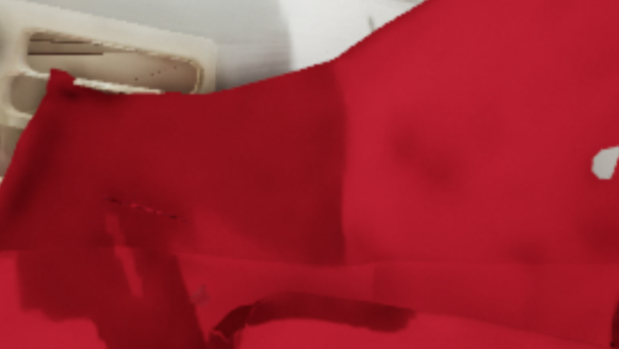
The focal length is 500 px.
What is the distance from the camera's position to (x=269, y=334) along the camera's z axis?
138mm

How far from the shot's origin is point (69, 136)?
16.7cm

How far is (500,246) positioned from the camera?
20.1 cm

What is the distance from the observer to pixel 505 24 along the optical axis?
0.165m

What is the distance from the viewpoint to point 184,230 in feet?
0.530

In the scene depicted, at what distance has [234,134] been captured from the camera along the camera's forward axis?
0.166 metres

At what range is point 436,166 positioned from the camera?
187mm

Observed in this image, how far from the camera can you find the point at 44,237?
0.499 ft
